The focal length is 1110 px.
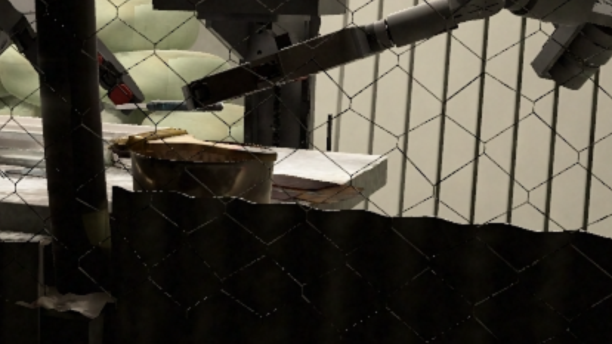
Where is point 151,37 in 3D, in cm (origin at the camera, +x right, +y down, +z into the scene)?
(-50.3, -43.8, 358.4)

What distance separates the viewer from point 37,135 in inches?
77.36

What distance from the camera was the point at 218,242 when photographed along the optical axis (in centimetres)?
131.0

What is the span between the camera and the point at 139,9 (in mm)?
3529

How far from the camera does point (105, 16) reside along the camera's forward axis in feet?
11.36

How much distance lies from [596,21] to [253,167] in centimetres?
60.4

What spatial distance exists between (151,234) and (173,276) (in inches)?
2.36

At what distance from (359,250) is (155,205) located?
252mm

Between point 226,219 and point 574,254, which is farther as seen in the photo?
point 226,219

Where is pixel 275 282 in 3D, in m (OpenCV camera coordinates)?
(-0.035, 0.129, 1.292)

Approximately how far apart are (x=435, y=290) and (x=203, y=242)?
0.27 metres

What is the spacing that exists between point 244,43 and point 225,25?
113 mm

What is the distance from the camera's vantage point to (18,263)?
1.31m

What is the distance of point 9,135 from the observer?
6.498 ft

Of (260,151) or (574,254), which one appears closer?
(574,254)

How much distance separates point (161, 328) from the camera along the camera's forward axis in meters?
1.35

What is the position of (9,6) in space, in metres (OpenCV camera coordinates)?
(-0.437, -0.244, 1.610)

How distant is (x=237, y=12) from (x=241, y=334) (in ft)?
2.65

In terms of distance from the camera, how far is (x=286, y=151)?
6.394ft

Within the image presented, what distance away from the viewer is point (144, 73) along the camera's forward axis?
3.44m
